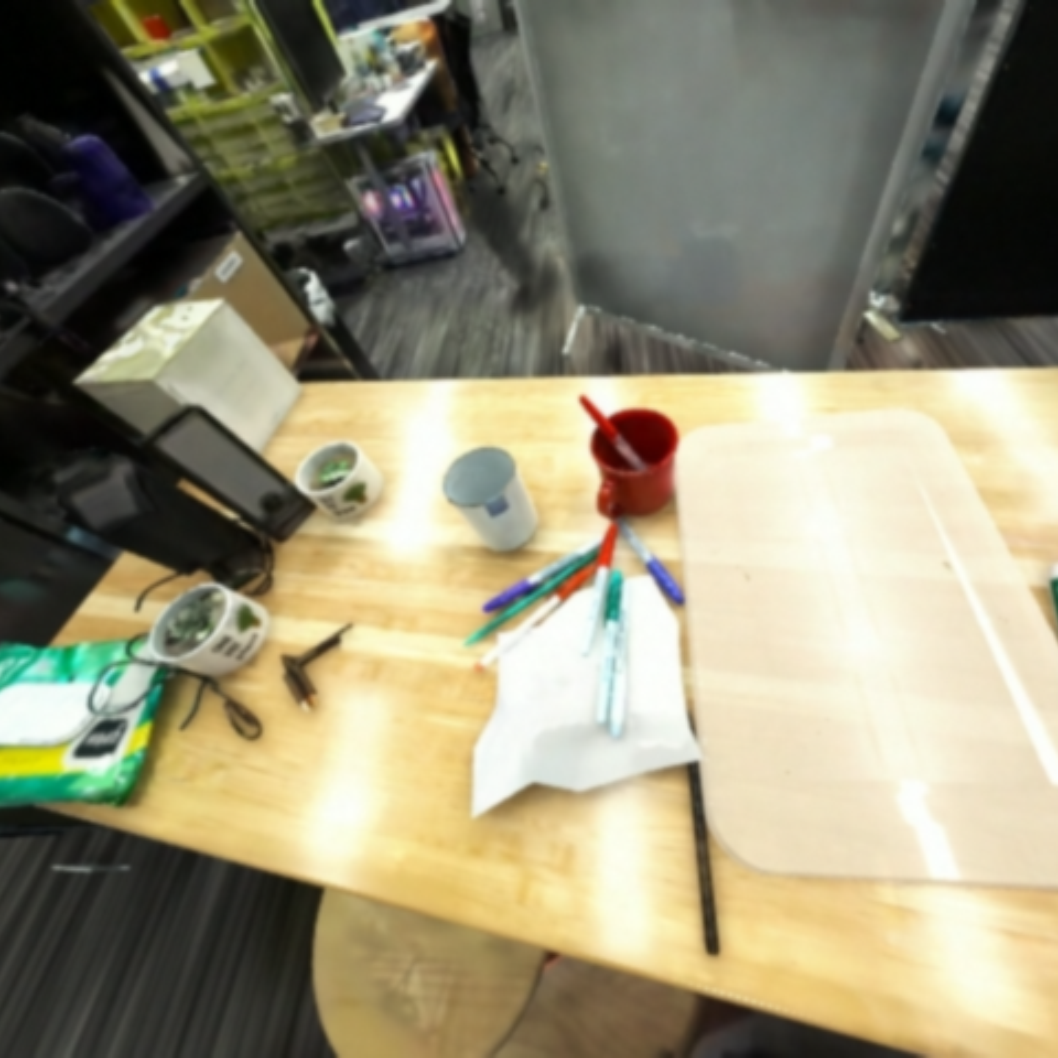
real distance the black rectangular slab located at <234, 488> to the translucent rectangular sheet located at <790, 655>: 59cm
the white paper located at <554, 679> observed depth: 40cm
true length of the translucent rectangular sheet located at <790, 655>: 41cm
farther object (the translucent rectangular sheet located at <790, 655> | the black rectangular slab located at <234, 488>): The black rectangular slab
